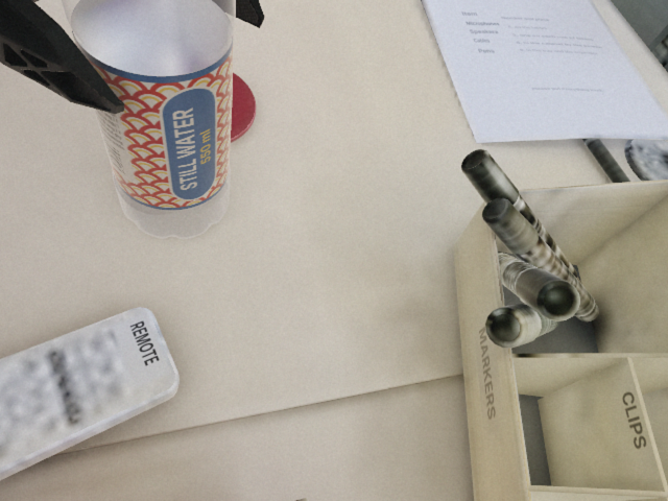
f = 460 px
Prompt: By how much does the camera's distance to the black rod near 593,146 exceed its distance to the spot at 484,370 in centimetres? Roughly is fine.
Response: 16

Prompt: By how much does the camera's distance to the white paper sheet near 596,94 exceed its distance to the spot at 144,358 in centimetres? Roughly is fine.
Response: 21

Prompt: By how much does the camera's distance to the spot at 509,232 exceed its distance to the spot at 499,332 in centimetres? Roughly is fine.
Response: 6

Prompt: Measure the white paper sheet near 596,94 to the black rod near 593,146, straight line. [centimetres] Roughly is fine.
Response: 7

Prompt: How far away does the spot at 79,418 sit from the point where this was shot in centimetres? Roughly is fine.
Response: 20

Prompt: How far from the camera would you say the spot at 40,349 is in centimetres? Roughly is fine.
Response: 21

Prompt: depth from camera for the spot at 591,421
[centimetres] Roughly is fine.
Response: 23

